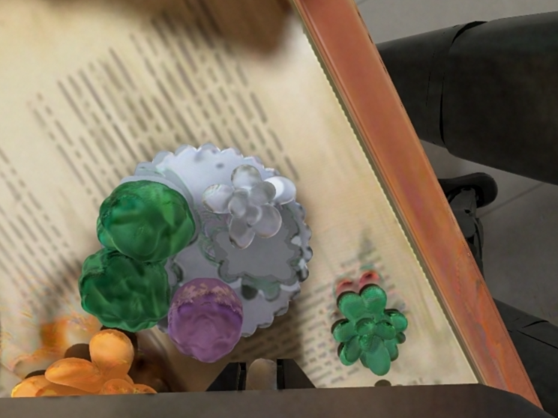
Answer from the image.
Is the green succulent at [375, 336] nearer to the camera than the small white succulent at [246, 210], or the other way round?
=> The small white succulent
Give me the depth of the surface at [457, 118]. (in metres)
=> 0.287 metres
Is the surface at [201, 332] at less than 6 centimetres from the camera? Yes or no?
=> No
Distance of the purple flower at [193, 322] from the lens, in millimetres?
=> 143 millimetres
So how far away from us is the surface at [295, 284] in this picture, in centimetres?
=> 15.4 centimetres
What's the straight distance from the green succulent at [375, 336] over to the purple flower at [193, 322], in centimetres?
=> 7.2 centimetres
